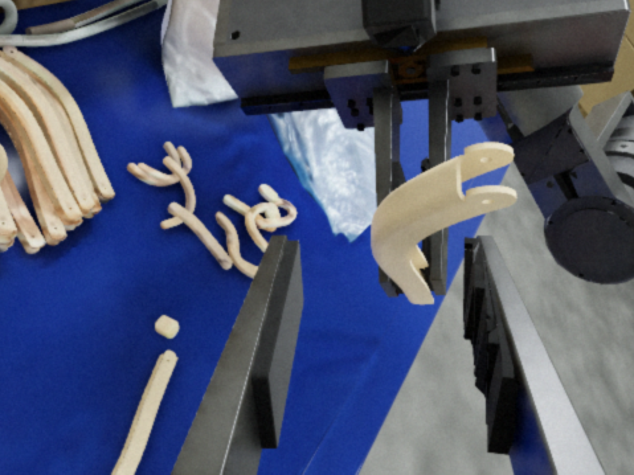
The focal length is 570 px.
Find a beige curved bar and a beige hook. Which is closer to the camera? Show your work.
Beige curved bar: at (417, 213), depth ~ 11.5 cm
Beige hook: at (170, 166), depth ~ 44.1 cm
Depths: 11.5 < 44.1
Closer: beige curved bar
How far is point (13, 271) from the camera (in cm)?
34.3
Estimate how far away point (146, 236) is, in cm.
41.4
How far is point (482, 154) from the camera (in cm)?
10.6
